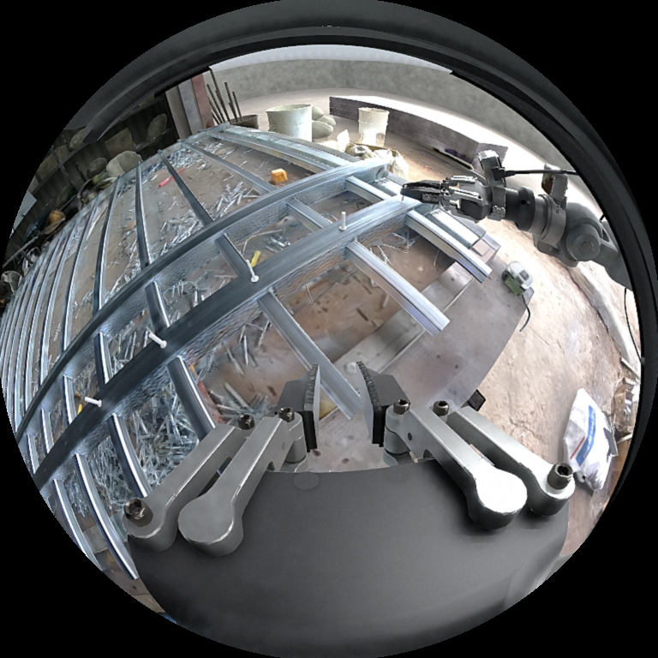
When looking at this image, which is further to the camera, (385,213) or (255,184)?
(255,184)

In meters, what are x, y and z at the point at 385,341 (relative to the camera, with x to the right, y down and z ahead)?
(0.063, 0.014, 0.252)

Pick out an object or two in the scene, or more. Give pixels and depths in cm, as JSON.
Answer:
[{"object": "white rounded box", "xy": [517, 283], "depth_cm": 31.3}]

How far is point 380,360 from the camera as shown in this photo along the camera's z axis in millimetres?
243

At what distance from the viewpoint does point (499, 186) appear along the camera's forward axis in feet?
0.68

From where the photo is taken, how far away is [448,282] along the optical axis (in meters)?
0.29

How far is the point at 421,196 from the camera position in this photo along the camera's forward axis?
275 mm

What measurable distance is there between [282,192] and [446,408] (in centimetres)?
37.7

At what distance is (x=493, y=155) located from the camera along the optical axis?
0.17 metres

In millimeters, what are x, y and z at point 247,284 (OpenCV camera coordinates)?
(-90, -48, 237)

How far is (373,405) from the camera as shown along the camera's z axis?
0.08 m

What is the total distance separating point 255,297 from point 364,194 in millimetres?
271

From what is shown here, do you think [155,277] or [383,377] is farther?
[155,277]

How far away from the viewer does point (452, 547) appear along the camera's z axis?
2.2 centimetres

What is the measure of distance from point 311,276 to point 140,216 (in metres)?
0.46

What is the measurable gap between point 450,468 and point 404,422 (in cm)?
2.3

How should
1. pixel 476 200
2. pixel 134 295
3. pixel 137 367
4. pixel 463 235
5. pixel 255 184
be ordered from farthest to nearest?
pixel 255 184 > pixel 463 235 > pixel 134 295 > pixel 476 200 > pixel 137 367

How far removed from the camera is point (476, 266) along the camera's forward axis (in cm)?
26.2
